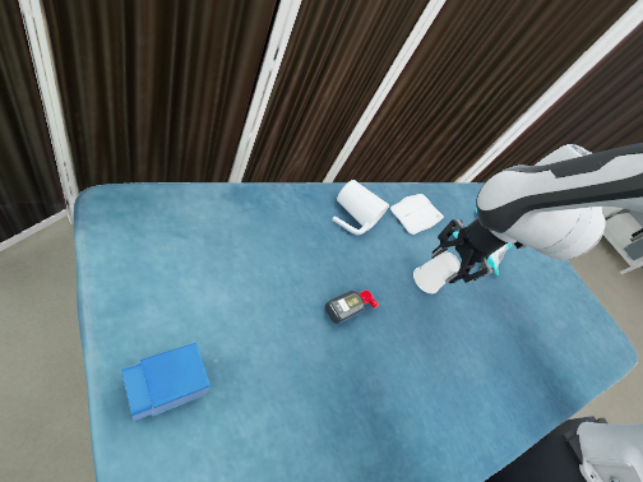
Is the blue box at (144,385) more distant from the camera than 0.8m? -> no
Work out how far the spot at (542,241) is from the camera's viewpoint. Roughly is fine. -> 0.51m
the camera and the white paper cup at (428,272) more than 1.3m apart? -> no
